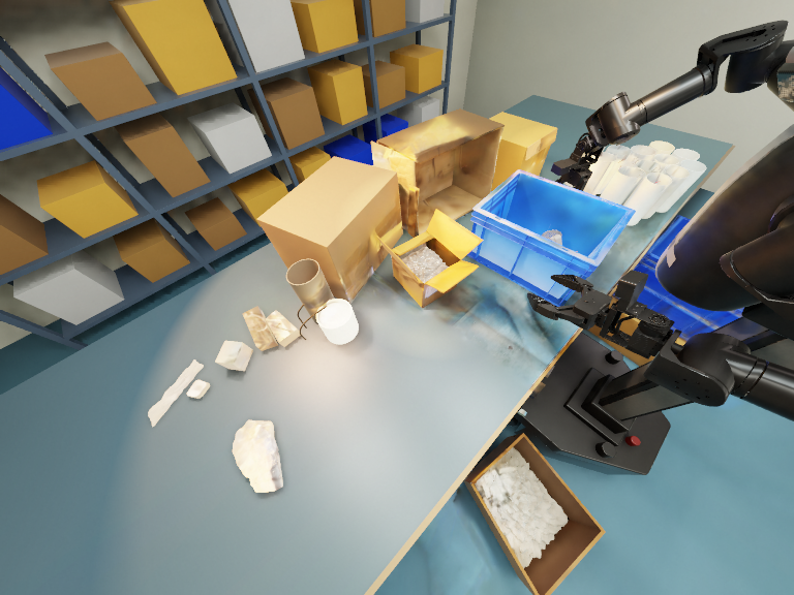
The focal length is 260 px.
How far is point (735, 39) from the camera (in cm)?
64.1
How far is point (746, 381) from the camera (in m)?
0.421
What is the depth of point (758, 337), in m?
0.564
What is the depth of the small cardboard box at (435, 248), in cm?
91.4
